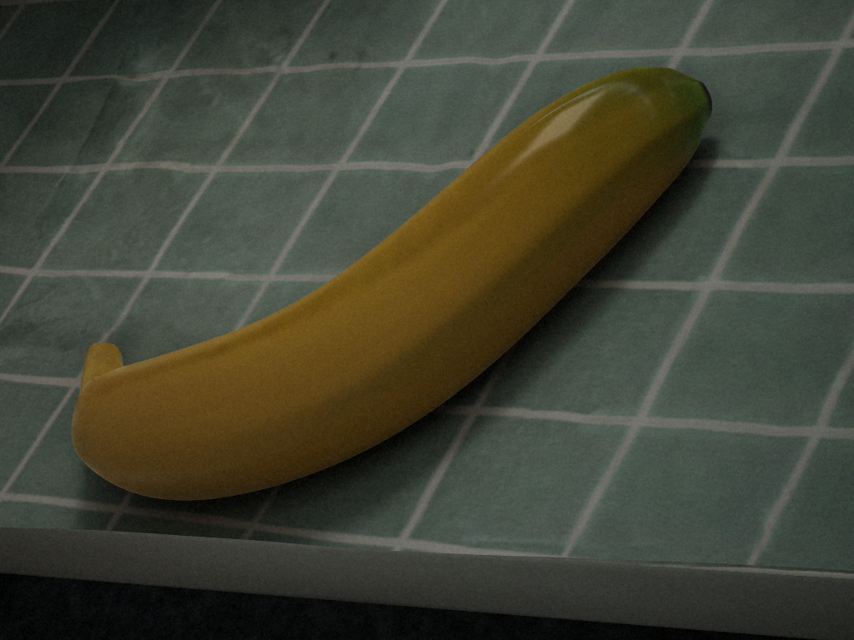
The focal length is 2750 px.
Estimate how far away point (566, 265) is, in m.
0.640
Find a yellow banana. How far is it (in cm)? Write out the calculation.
Position in the image: (406, 341)
Edges: (92, 469), (696, 150)
Size in the image = √((696 − 92)² + (469 − 150)²) = 683 px
Actual size ≈ 16.3 cm
Distance from the camera = focal length × actual size ÷ size in the image = 2750 × 16.3 ÷ 683 = 65.6 cm
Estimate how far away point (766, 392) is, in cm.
59.7
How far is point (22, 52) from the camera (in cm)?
88.2
